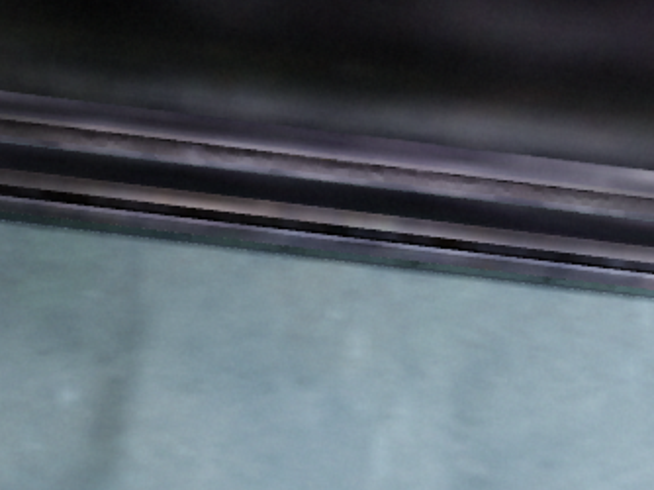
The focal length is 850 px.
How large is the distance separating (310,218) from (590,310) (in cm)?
6.7

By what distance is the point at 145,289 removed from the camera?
191mm

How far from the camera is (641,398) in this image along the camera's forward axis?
181mm

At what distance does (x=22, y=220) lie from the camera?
0.200 m

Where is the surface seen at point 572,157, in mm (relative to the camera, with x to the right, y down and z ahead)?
(58, -20, 199)

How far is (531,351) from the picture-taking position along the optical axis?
7.31 inches

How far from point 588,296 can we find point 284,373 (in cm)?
7.2

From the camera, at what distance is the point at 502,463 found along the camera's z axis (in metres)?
0.174

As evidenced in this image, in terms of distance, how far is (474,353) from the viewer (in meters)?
0.185

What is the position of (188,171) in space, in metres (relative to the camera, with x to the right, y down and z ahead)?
(-0.029, -0.015, 0.184)

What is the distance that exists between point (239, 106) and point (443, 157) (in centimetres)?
4.9

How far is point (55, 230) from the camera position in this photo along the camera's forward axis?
198 millimetres

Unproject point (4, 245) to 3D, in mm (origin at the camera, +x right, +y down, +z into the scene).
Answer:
(-72, 1, 195)

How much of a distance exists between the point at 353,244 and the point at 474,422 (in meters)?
0.048

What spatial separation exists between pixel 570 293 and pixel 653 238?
2.3 cm

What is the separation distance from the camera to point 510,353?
7.29 inches

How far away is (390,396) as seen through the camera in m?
0.180

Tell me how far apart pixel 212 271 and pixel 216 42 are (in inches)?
1.98
